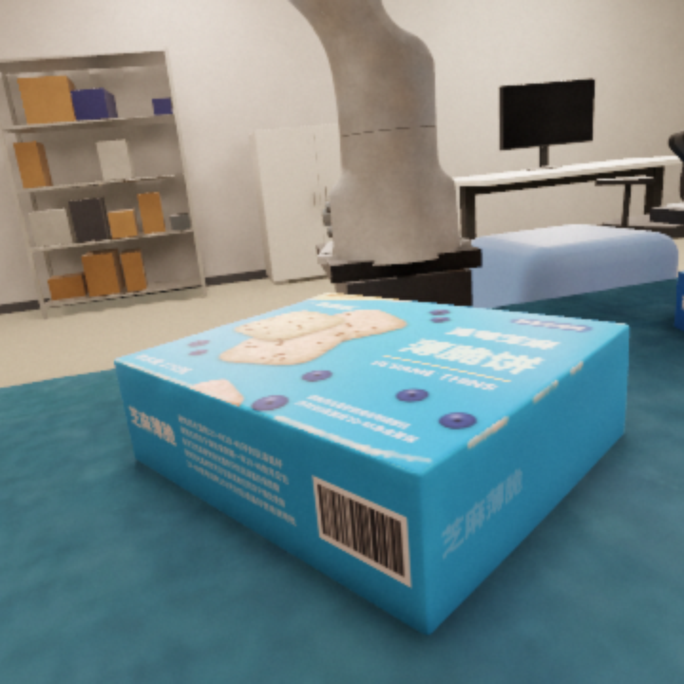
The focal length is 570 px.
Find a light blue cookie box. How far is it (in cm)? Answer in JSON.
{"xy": [398, 502], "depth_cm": 14.1}
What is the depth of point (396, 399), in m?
0.174
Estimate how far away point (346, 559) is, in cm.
16.4
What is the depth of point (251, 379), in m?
0.206
